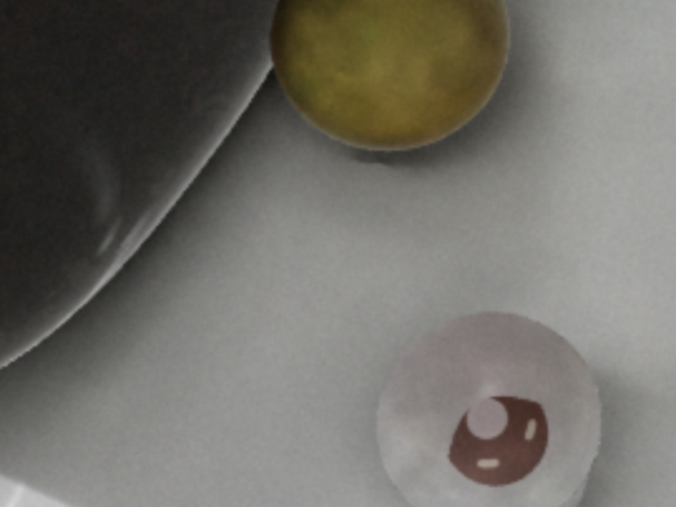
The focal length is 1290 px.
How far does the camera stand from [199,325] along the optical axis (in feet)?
1.192

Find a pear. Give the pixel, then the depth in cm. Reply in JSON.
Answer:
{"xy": [380, 79], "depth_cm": 31.9}

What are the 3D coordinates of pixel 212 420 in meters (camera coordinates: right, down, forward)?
(-0.034, 0.045, 0.351)

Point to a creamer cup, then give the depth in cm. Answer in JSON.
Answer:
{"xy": [518, 427], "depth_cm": 28.1}

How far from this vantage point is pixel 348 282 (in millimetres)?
357

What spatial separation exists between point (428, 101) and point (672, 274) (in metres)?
0.079

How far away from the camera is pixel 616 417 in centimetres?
32.4

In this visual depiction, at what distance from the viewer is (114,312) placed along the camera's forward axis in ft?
1.219

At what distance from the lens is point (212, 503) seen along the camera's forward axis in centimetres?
34.2

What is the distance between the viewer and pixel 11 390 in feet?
1.215

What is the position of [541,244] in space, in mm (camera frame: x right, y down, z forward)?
(55, -2, 346)

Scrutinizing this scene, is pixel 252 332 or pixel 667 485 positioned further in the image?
pixel 252 332

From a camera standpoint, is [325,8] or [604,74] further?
[604,74]

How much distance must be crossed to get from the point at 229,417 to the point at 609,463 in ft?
0.333

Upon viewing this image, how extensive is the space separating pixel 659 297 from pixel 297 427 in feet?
0.332

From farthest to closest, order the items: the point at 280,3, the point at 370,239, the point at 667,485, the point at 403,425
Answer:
the point at 370,239 > the point at 280,3 > the point at 667,485 > the point at 403,425

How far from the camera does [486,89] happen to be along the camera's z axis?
335 millimetres

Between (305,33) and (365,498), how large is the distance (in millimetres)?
119

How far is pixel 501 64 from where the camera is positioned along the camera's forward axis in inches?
13.26
